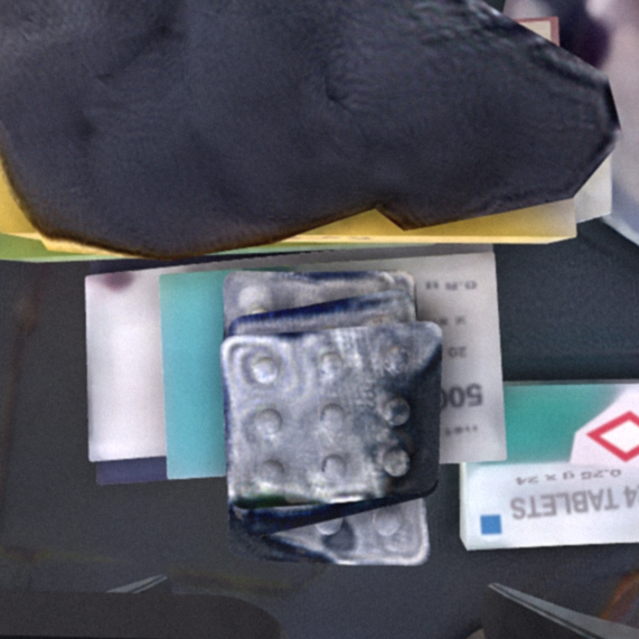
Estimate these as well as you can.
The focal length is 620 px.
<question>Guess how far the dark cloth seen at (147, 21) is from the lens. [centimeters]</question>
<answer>14.4 cm.</answer>
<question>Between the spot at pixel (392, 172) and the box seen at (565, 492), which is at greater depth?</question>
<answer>The box seen at (565, 492).</answer>
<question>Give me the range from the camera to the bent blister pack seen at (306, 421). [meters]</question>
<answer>0.188 m.</answer>
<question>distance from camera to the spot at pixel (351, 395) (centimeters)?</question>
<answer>18.8 cm.</answer>
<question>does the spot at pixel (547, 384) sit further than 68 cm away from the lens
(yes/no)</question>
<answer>No.</answer>
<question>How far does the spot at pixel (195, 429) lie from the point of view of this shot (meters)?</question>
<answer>0.207 m.</answer>
